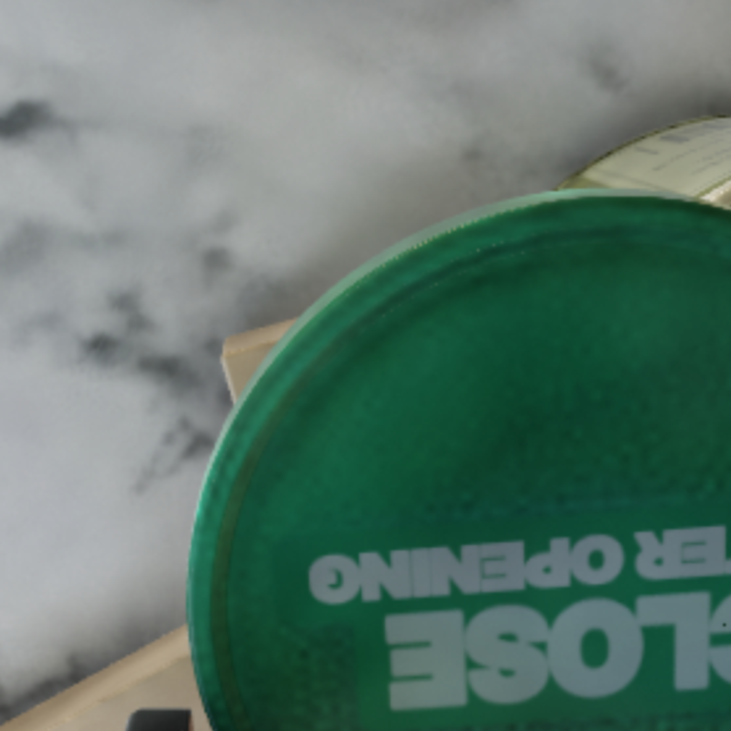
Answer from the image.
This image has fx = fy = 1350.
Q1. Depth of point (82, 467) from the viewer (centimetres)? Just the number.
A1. 20.6

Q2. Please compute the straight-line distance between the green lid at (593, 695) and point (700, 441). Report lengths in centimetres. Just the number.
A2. 3.0

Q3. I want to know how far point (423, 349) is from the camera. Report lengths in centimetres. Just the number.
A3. 13.7

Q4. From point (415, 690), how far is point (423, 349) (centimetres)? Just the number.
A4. 3.8

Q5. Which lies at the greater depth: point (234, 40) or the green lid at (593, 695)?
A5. point (234, 40)

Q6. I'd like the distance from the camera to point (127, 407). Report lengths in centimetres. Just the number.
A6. 20.4

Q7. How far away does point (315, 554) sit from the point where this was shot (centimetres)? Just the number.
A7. 14.1

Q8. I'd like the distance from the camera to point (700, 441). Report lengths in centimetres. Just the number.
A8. 14.0

